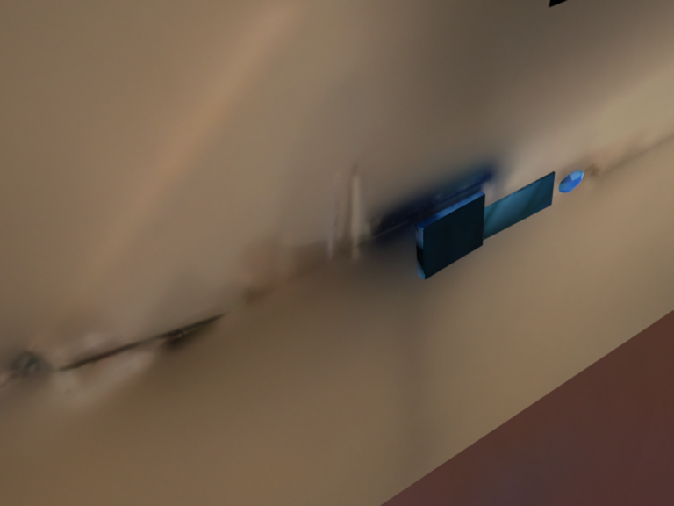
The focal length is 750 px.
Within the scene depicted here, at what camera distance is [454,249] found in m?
1.356

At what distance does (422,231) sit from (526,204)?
27.4 cm

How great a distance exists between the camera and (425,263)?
132.3cm

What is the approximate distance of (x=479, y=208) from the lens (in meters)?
1.342

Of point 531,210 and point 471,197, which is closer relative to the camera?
point 471,197

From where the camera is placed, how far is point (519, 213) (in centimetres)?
143.9

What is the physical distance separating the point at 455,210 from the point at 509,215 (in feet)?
0.558

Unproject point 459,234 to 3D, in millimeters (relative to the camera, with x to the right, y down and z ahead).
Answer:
(220, -34, 1343)

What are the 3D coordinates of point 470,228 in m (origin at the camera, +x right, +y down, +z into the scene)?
(0.243, -0.044, 1.357)

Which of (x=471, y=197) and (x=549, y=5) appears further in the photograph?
(x=471, y=197)

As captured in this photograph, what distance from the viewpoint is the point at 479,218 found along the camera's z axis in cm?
135.7

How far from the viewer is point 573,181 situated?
1.473 metres

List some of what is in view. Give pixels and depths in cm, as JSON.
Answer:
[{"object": "dark square box", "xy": [454, 224], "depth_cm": 131.9}]

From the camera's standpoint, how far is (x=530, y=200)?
1.435 meters

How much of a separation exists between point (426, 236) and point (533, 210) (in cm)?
29.0

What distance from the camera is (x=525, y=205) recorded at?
1433mm

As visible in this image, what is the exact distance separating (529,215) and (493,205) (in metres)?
0.119

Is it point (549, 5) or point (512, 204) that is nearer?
point (549, 5)
